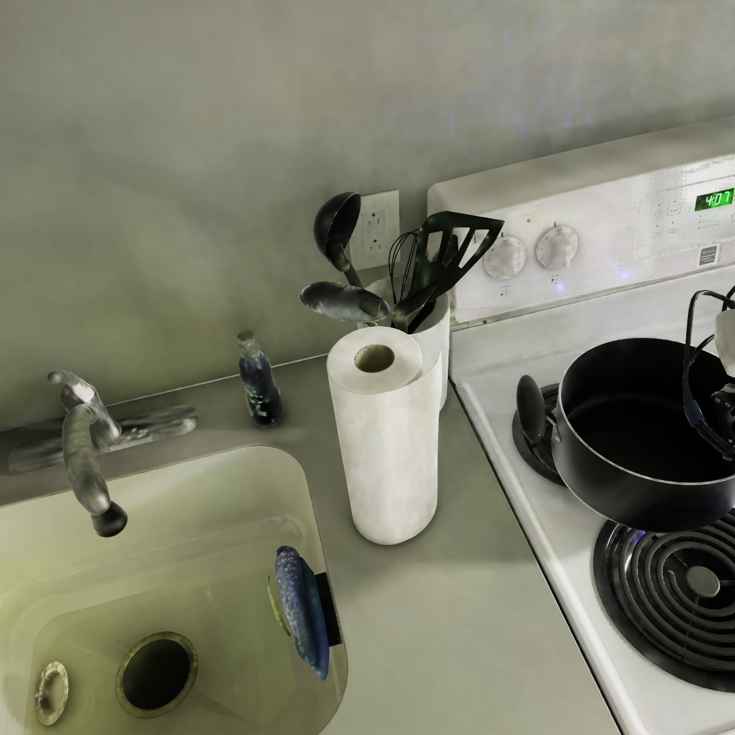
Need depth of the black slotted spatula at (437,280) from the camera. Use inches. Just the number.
30.4
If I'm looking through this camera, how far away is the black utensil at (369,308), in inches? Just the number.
28.2
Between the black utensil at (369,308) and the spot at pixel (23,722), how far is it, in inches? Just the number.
28.6
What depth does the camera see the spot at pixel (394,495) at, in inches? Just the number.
27.3
